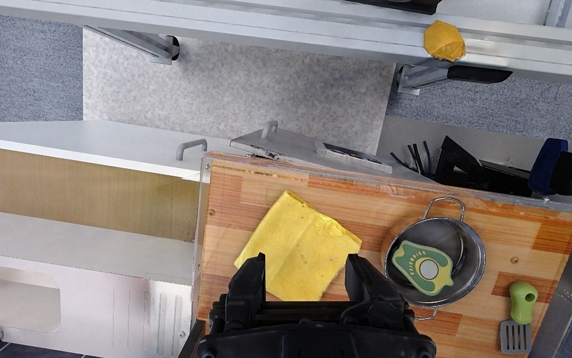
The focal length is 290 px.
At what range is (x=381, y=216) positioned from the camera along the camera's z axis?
1.022 ft

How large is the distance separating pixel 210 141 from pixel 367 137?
43.3cm

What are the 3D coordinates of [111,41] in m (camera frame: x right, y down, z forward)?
(-0.481, -0.379, 0.786)

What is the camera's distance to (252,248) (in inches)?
12.51

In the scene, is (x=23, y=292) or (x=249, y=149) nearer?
(x=249, y=149)

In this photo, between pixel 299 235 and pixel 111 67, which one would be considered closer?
pixel 299 235

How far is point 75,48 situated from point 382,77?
856 millimetres

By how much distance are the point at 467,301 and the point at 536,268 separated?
81 mm

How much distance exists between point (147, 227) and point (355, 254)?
341mm

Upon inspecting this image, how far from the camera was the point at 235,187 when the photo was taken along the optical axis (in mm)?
311

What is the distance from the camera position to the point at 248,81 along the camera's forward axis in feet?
2.60

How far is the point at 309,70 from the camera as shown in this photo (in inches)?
30.75

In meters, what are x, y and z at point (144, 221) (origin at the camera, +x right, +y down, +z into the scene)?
(-0.203, 0.062, 0.411)

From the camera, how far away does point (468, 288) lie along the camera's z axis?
295 millimetres

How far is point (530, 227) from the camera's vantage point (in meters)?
0.31

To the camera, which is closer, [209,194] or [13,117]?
[209,194]

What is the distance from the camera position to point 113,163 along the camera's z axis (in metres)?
0.39
